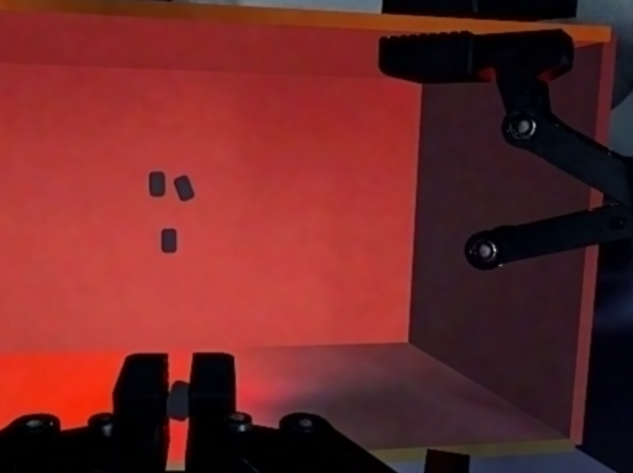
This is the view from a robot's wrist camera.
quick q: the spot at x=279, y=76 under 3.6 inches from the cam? No.
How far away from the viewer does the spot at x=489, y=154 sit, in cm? 19.9
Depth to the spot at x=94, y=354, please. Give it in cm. 21.1
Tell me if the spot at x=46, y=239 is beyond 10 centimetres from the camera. Yes.
